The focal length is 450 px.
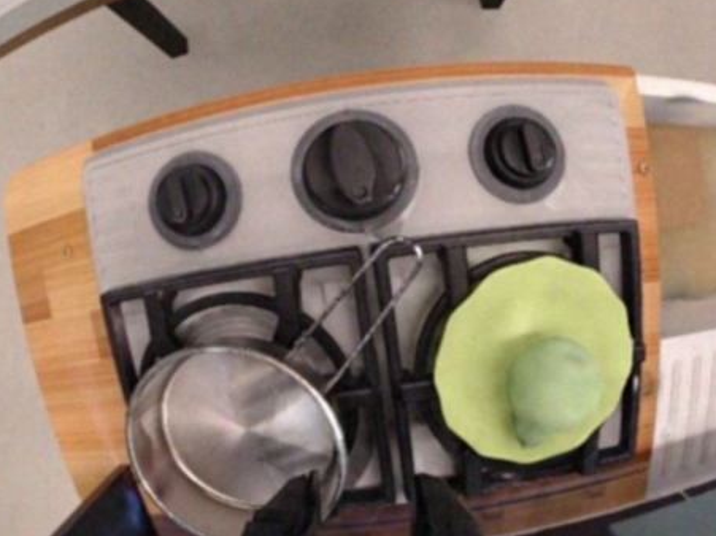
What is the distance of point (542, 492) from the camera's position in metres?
0.23

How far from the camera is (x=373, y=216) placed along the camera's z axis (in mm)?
203

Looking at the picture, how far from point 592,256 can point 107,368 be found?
0.872ft

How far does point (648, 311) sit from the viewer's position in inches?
8.64

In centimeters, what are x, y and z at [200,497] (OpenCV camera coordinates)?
(-8.0, 11.2, 19.3)

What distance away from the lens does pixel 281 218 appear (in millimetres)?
209

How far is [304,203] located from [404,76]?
0.08m

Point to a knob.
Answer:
(370, 165)

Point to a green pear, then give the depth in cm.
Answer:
[551, 379], 15.3 cm

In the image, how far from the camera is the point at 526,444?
6.96 inches

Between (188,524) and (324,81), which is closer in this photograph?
(188,524)

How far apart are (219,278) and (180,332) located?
4.0 cm

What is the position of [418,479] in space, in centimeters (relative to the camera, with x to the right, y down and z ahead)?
(1.9, 6.6, 12.9)

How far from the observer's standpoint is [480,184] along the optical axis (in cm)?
20.5

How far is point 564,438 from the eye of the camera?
0.618 ft

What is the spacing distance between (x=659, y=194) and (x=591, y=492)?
205mm

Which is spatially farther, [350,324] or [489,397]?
[350,324]

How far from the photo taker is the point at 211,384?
7.67 inches

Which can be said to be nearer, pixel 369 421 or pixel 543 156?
pixel 543 156
